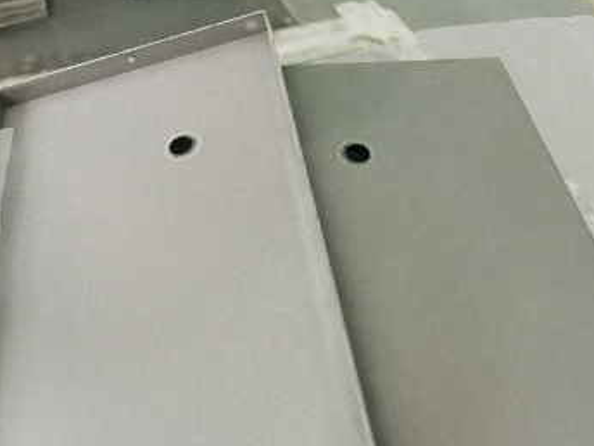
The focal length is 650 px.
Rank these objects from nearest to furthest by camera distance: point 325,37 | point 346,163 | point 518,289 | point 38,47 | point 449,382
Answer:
point 449,382
point 518,289
point 346,163
point 38,47
point 325,37

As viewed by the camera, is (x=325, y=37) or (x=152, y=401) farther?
(x=325, y=37)

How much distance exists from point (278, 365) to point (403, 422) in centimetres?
4.6

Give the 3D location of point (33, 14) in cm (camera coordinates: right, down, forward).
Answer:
(-15.6, -12.3, 38.5)

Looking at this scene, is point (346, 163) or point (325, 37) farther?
point (325, 37)

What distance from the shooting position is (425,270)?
0.853 ft

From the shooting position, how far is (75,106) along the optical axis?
0.329 meters

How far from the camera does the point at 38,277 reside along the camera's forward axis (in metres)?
0.275

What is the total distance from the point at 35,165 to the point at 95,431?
0.138m

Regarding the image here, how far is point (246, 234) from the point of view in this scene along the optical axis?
0.264 meters

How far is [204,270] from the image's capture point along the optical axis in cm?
25.8

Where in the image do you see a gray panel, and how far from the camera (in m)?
[228, 303], 0.248 m

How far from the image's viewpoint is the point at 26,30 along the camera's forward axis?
1.253ft

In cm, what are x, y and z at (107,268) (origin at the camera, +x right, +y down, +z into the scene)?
(-7.7, 1.8, 26.9)

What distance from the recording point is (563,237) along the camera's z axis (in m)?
0.275

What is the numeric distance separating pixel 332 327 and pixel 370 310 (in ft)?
0.070

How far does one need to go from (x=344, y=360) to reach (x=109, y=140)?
0.523 ft

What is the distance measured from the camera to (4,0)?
0.367m
